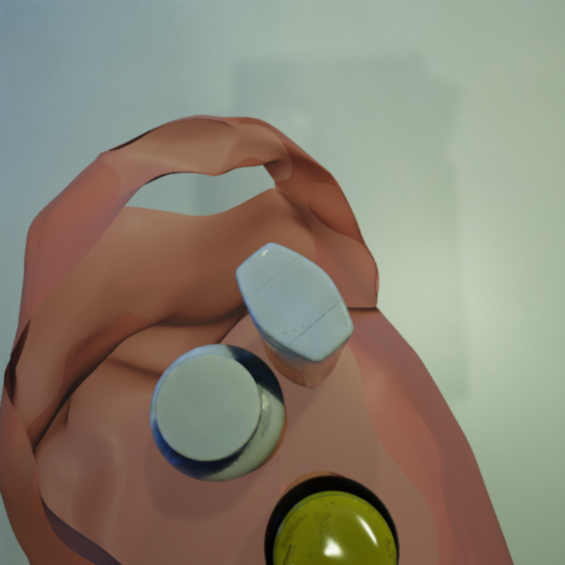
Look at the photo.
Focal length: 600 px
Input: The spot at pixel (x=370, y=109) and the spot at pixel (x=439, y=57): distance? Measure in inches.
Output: 2.3
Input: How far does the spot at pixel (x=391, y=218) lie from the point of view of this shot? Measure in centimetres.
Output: 34.7
